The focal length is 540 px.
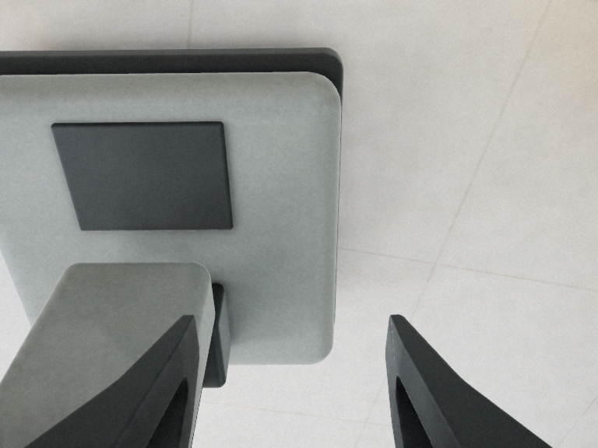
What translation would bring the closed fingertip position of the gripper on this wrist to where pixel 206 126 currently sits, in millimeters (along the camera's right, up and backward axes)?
(-104, 139, -484)

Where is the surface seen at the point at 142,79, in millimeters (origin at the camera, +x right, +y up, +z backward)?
(-183, 169, -634)

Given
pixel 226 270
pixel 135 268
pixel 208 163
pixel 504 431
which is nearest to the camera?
pixel 504 431

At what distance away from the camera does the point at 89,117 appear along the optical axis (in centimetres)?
62.3

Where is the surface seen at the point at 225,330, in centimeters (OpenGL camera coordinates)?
(-10.3, -14.9, -76.1)

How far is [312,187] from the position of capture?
26.53 inches

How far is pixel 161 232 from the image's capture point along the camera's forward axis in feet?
2.34

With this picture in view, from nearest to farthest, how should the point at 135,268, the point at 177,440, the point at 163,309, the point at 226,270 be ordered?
1. the point at 177,440
2. the point at 163,309
3. the point at 135,268
4. the point at 226,270

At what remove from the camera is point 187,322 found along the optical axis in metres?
0.13

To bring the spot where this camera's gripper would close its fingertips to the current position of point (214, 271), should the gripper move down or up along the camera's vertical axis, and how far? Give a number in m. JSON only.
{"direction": "down", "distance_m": 0.038}

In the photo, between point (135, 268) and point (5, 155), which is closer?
point (135, 268)

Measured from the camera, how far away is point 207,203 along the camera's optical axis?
26.69 inches

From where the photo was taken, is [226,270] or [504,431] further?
[226,270]

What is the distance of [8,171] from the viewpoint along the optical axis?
661mm

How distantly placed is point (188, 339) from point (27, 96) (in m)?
0.60

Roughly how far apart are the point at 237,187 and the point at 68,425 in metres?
0.59

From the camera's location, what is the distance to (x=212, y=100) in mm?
619

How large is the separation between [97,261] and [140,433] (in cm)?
69.3

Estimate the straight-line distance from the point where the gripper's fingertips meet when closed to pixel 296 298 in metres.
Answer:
0.64

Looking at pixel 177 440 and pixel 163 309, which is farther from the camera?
pixel 163 309

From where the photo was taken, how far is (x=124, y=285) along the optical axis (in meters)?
0.58

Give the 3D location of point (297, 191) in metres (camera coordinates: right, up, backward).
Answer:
(-0.002, 0.040, -0.676)

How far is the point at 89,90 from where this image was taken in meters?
0.62

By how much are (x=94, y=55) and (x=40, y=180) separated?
172 mm

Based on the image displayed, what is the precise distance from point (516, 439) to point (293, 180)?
59.3 cm

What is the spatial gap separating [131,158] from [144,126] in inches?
1.80

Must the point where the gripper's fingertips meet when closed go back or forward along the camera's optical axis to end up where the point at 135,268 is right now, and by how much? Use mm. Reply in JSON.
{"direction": "forward", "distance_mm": 464}
